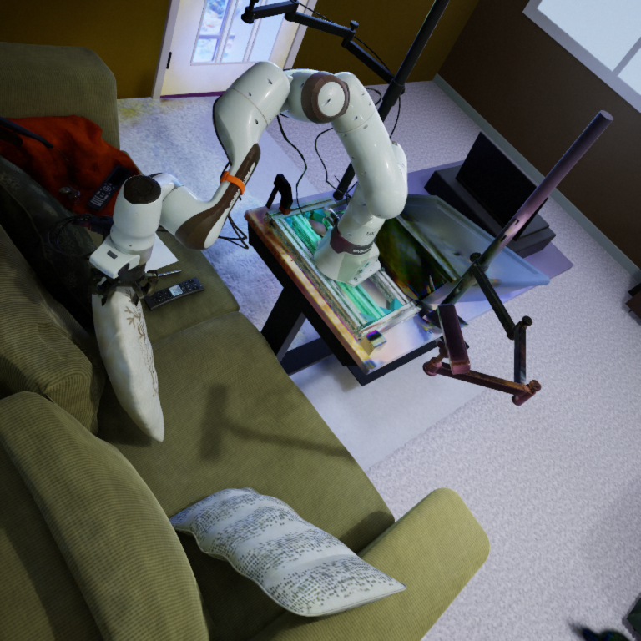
How long would a straight line from the white pillow at pixel (120, 340) to the sofa back cushion at pixel (123, 594) be? (in meters) 0.5 meters
how far away is the spot at pixel (253, 592) from the camera in this shot
(in meters) 1.5 meters
From the camera's viewpoint, is the white pillow at pixel (120, 340) closer in than the spot at pixel (229, 570)? Yes
Do you think the sofa back cushion at pixel (123, 594) or the spot at pixel (218, 320) is closer to the camera? The sofa back cushion at pixel (123, 594)
4 meters — is the remote control at pixel (162, 300) closer than that to the camera? Yes
Tell me whether the spot at pixel (193, 564) is closer to the camera than the spot at pixel (100, 470). No
Depth of the spot at pixel (395, 587) from the viewer? (in meters) 1.2 meters
Give me the depth of the spot at pixel (114, 95). (in meters) 2.1 meters
